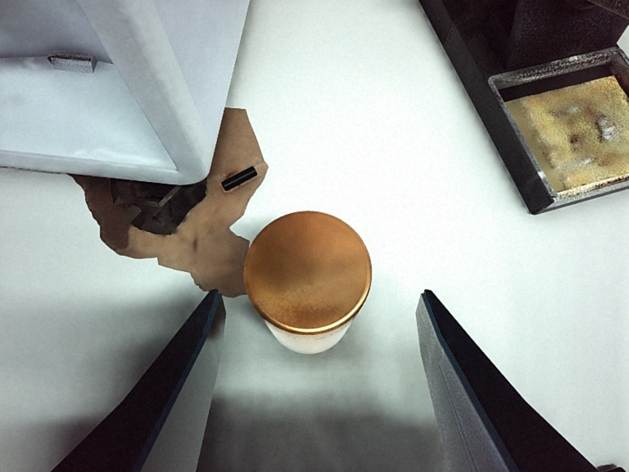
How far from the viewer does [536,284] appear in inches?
6.58

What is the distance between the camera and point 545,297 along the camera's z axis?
6.51 inches

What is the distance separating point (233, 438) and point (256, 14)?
0.690 ft

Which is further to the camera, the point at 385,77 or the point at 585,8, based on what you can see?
the point at 385,77

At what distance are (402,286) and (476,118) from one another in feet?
0.31

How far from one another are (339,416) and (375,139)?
0.405 ft

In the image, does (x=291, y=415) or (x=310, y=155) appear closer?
(x=291, y=415)

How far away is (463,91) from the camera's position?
202 mm

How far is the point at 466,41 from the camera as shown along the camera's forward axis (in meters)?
0.19

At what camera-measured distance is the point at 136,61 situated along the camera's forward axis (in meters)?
0.11

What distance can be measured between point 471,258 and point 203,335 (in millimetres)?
119

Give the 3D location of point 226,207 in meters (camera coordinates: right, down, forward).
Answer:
(-0.040, -0.013, 0.178)

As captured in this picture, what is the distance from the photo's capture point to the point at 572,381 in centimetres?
15.4

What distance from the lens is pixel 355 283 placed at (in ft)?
0.33

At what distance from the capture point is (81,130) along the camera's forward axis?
170mm

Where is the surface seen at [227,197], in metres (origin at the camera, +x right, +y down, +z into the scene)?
(-0.040, -0.017, 0.180)

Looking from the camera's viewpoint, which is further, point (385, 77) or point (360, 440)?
point (385, 77)
